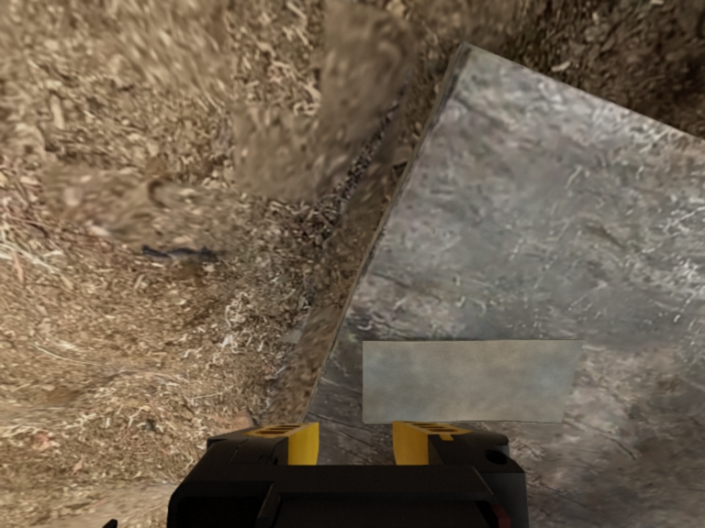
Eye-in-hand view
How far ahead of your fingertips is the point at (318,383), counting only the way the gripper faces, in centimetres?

4.1 cm

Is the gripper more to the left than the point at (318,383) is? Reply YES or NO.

NO

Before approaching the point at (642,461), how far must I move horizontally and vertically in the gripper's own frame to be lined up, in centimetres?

22.8 cm right and 5.5 cm down

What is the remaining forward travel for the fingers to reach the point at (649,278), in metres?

0.010 m

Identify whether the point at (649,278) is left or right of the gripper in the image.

right

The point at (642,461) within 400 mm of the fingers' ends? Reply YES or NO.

YES

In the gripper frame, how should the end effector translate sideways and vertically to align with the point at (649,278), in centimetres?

18.4 cm right and 8.7 cm up

